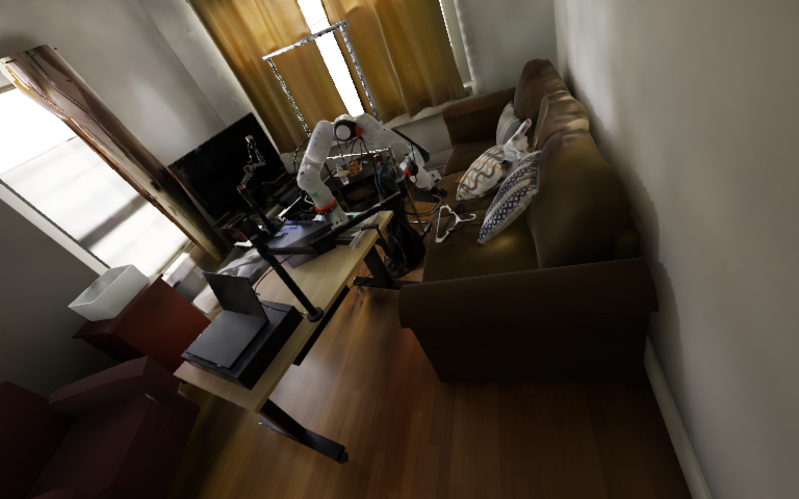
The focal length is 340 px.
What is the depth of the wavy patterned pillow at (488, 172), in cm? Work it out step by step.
Physical size ≈ 41.4 cm
Edge pixels: (460, 200), (506, 155)
Size in pixels = √((506 − 460)² + (200 − 155)²) = 64 px
Depth = focal length × physical size ÷ size in pixels = 340 × 41.4 ÷ 64 = 219.9 cm
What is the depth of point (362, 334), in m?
2.367
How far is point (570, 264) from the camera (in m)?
1.396
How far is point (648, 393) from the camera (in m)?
1.509
